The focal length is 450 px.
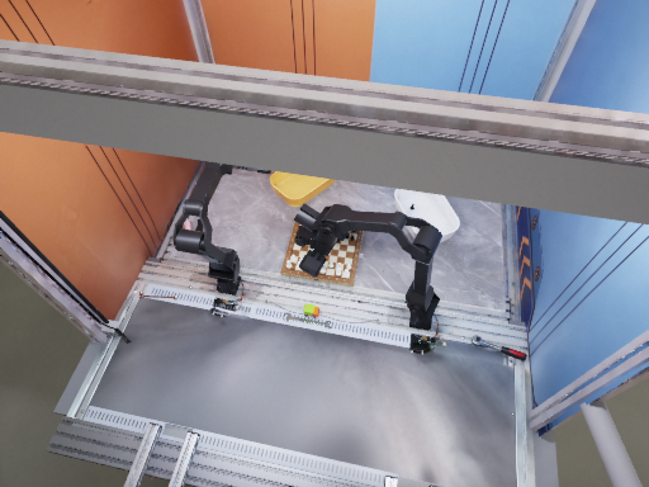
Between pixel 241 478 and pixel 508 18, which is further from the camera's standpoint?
pixel 508 18

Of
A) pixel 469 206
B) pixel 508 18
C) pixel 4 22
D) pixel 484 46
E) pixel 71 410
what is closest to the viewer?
pixel 4 22

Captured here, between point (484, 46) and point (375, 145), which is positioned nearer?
point (375, 145)

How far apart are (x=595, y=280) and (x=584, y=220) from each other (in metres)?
0.17

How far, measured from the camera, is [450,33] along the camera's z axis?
4.755 ft

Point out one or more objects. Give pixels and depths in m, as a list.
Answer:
- ratchet wrench (477,340): 1.309 m

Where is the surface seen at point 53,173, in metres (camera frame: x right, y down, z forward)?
(-0.625, -0.162, 1.036)

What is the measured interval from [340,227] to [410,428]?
570 millimetres

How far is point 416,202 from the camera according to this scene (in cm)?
163.2

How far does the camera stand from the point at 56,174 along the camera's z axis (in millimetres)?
1044

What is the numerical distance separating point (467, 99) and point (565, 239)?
2.858ft

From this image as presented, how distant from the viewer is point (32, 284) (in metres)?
1.06

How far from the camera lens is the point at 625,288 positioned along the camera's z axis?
85.4cm

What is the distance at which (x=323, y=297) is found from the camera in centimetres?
142.5

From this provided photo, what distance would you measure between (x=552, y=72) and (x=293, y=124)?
4.214 ft

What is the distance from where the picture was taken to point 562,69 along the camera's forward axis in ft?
4.65

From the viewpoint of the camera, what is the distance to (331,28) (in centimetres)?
151.2

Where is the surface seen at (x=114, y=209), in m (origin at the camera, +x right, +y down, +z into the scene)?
(-0.598, -0.096, 1.279)
